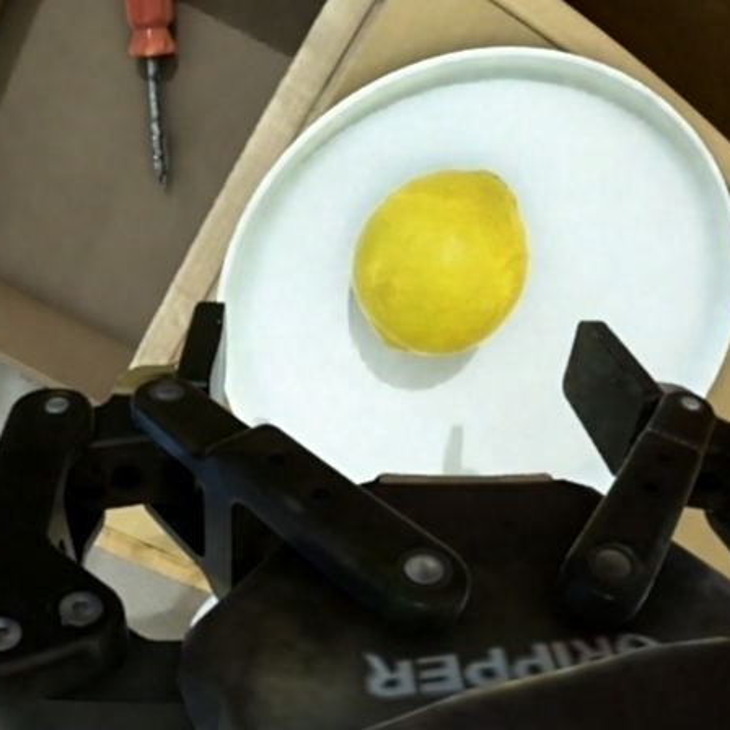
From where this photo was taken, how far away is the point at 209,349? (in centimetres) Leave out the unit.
13
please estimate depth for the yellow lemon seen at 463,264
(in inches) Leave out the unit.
9
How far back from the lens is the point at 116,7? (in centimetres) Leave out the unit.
38
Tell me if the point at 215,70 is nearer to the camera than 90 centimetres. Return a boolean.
true
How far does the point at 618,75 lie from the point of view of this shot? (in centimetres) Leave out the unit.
25
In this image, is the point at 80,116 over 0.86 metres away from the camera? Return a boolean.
false
